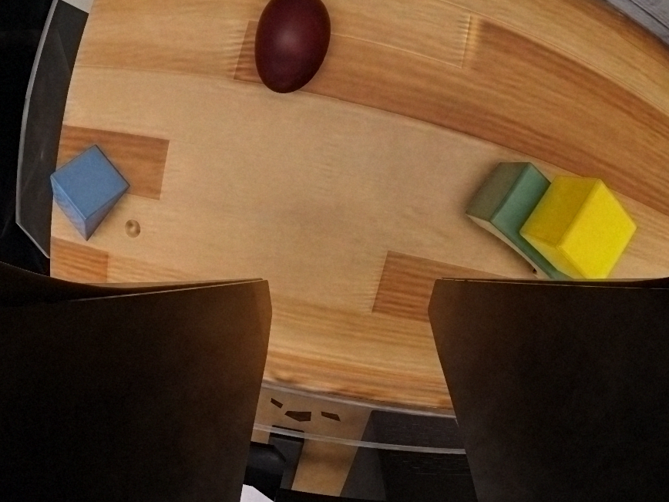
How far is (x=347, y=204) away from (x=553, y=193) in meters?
0.087

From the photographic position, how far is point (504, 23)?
0.147 metres

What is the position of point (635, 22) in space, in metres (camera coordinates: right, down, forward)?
(0.179, -0.133, 0.145)

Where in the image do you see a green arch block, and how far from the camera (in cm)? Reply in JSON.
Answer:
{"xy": [495, 212], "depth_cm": 13.7}

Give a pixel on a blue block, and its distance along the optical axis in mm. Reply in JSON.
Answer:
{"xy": [92, 188], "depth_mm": 147}

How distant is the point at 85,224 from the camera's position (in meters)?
0.145

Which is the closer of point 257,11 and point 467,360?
point 467,360

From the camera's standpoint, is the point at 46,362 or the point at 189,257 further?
the point at 189,257

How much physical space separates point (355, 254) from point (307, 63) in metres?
0.085

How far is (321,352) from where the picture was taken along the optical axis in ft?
0.589

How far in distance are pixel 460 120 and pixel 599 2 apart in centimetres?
12.2

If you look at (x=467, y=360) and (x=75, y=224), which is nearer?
(x=467, y=360)

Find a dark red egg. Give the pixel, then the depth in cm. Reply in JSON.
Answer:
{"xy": [284, 48], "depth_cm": 13.6}

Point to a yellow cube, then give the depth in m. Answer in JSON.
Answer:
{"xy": [587, 210], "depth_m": 0.108}

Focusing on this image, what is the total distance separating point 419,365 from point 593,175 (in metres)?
0.136

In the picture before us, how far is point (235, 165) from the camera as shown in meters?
0.159

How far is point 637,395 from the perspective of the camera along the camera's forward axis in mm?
25

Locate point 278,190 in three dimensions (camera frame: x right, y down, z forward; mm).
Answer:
(-24, -26, 162)

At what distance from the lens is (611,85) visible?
15.4cm

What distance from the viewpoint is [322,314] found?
6.90 inches

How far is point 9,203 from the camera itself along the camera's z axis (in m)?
0.202
